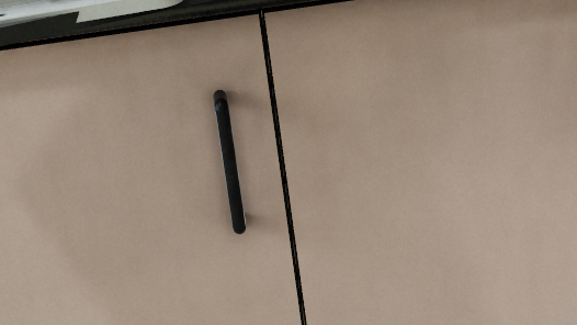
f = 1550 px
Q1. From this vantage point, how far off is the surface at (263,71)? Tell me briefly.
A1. Roughly 113 cm.

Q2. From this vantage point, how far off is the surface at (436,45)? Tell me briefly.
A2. Roughly 113 cm.

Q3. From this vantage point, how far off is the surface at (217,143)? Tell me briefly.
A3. Roughly 114 cm.

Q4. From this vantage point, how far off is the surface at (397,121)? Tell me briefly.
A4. Roughly 115 cm.

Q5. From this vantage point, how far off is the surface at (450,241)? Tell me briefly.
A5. Roughly 118 cm.

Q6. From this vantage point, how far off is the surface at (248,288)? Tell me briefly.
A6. Roughly 118 cm.

